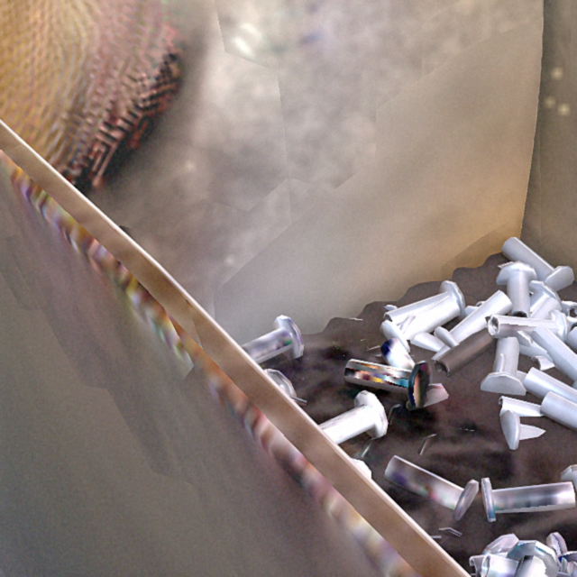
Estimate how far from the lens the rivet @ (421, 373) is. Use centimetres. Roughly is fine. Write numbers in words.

thirty-nine centimetres

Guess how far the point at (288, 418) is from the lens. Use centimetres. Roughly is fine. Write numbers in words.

seventeen centimetres

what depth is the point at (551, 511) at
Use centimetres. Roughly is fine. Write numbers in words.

thirty-seven centimetres

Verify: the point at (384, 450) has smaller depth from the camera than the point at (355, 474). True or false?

false

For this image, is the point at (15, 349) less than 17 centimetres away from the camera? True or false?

false

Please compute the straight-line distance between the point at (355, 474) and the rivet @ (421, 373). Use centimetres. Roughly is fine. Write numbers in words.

twenty-three centimetres

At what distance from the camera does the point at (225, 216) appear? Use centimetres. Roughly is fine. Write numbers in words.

forty centimetres

